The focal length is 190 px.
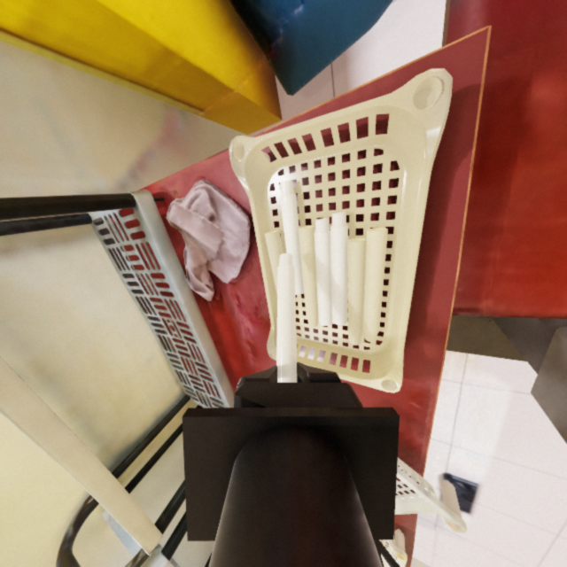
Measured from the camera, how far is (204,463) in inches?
3.61

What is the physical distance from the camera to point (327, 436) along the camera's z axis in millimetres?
90

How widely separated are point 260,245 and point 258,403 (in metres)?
0.201

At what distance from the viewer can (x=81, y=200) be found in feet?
0.834

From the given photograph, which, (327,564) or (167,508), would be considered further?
(167,508)

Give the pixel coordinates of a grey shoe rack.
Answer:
(127,512)

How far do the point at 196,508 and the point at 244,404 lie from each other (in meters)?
0.049

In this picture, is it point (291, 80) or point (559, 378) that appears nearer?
point (559, 378)

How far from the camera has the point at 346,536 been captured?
55 millimetres

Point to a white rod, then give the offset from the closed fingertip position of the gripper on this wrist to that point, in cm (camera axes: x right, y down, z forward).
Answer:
(284, 291), offset (-0.2, -7.9, 0.5)

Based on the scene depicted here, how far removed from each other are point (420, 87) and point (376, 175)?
64 mm

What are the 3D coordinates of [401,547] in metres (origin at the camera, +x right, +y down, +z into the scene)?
(0.263, 0.586, 0.428)

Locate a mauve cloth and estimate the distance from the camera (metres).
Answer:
(225, 243), 0.317 metres

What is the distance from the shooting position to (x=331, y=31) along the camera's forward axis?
1.786 feet

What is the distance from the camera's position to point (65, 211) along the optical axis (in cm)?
24.4

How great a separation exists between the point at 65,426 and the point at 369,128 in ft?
1.546

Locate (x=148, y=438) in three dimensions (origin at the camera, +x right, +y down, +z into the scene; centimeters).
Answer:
(-35.3, 40.4, 50.2)

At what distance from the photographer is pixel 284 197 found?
0.727 feet

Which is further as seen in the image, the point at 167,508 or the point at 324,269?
the point at 167,508

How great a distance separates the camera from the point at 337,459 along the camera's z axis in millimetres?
81
